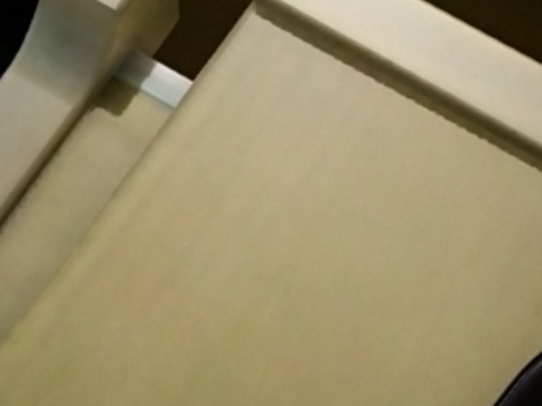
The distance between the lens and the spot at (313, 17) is 0.52 meters.
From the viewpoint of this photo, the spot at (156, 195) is 0.51 meters away.
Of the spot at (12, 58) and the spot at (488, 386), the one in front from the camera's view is the spot at (488, 386).
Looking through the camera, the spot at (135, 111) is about 0.56 meters away.
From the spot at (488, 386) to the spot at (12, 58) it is 0.89 meters.
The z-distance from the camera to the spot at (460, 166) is 0.51 meters.
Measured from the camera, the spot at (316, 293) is 0.50 meters away.
